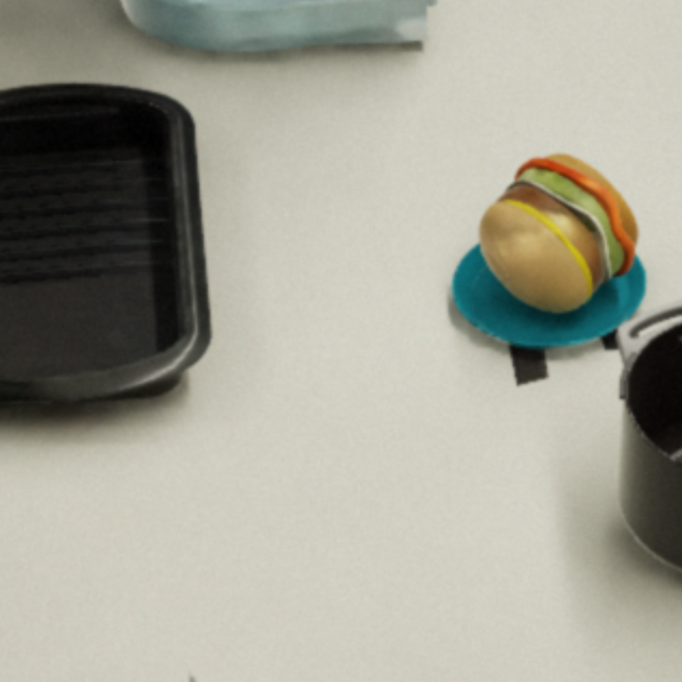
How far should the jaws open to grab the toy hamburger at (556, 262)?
About 0.08 m.

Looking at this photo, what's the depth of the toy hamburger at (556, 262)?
The toy hamburger at (556, 262) sits about 3.11 m away.

